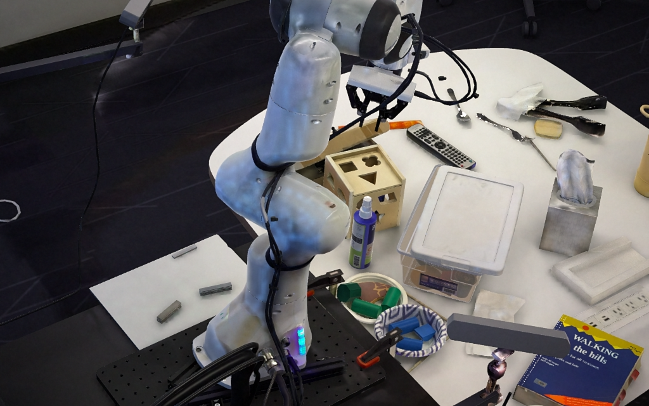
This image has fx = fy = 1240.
Estimate the distance between the camera and the white board at (186,303).
a) 8.1 metres
b) 4.4 metres
c) 2.4 metres
Answer: c) 2.4 metres
What's the camera's distance to the clear plastic storage bin at (423,269)?
a) 1.5 metres
b) 2.7 metres
c) 0.9 metres
d) 0.5 metres
Answer: b) 2.7 metres
In three-dimensional space, how far apart are the white rectangular slab at (578,271) and the white board at (186,303)?
a) 0.9 metres
b) 1.7 metres
Answer: a) 0.9 metres
From where this photo was taken, how far away is the white rectangular slab at (578,271)?
a) 1.4 metres
b) 2.8 metres
Answer: b) 2.8 metres
How far are the clear plastic storage bin at (423,269) and the remote control at (450,159) from each other?
a) 0.2 metres
b) 0.9 metres
c) 0.1 metres
d) 0.5 metres
Answer: d) 0.5 metres
Not the pixel distance, the real one: how far is the spot at (542,249) from the spot at (371,153)?
a) 0.2 metres
b) 0.5 metres
c) 0.3 metres
Answer: b) 0.5 metres
Could you work out the distance between the spot at (286,110) and the spot at (108,236)?
a) 0.4 metres
b) 0.9 metres
c) 4.5 metres
d) 2.1 metres
Answer: d) 2.1 metres
